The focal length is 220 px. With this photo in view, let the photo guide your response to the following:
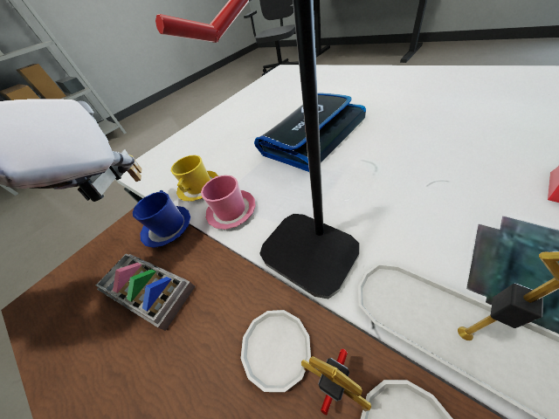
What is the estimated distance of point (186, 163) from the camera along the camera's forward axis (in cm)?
45.0

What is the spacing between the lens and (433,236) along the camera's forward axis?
0.991 feet

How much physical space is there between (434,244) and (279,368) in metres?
0.246

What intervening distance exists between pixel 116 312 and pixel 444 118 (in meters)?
0.696

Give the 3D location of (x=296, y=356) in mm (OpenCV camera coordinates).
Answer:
(17, 157, 235)

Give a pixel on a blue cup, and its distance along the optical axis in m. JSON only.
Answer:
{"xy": [166, 216], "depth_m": 0.354}

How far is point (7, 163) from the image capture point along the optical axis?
0.184m

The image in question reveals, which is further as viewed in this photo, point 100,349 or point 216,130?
point 216,130

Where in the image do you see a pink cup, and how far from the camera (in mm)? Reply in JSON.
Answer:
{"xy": [231, 206], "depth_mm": 356}

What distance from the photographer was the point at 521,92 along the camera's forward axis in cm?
48.8

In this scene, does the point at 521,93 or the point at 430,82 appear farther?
the point at 430,82

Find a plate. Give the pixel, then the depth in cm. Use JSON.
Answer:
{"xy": [265, 362], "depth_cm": 23.6}

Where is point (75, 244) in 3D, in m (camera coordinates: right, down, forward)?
(-1.431, 0.246, 1.510)

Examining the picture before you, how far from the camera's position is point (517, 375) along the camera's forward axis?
199 mm

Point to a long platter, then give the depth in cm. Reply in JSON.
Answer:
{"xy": [519, 363], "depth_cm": 20.4}

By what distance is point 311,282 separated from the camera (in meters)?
0.277

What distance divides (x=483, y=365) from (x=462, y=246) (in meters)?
0.134

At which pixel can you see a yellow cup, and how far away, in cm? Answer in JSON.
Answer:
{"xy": [194, 174], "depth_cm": 41.1}

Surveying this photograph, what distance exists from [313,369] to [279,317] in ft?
0.281

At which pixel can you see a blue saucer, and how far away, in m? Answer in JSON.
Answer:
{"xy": [150, 241], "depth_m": 0.378}

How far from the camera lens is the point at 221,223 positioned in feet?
1.248

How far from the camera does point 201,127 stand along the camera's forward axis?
0.666 meters

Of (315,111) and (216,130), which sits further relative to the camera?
(216,130)
